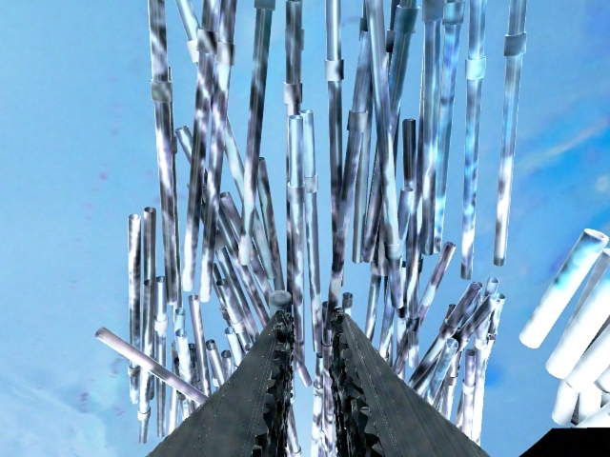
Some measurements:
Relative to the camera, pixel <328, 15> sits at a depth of 0.08 meters.
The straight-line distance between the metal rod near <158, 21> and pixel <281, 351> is 0.07 meters.
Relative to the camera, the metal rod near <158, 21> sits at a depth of 0.08 meters.
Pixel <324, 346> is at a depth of 0.12 meters.
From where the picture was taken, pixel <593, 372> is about 0.11 meters away.
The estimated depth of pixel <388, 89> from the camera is 0.08 meters.
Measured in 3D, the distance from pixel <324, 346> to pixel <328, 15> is 0.09 meters.
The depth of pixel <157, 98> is 0.08 meters.
